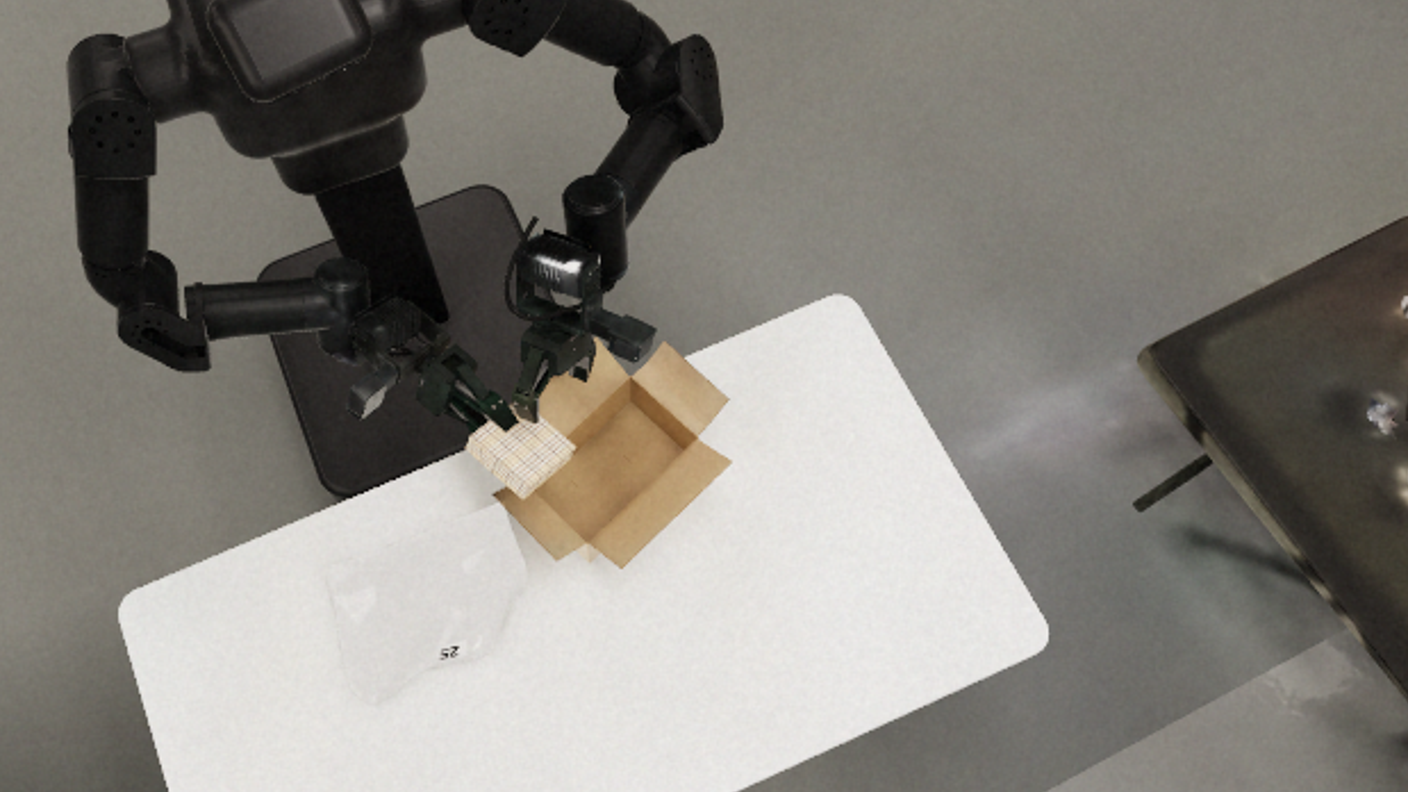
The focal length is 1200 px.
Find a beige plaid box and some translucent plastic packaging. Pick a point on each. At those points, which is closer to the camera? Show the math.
Beige plaid box: at (517, 460), depth ~ 151.4 cm
Translucent plastic packaging: at (435, 572), depth ~ 171.6 cm
Compare the depths: 151.4 < 171.6
Answer: beige plaid box
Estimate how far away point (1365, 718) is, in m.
2.291
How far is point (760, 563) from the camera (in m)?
1.697
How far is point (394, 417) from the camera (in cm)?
239.9
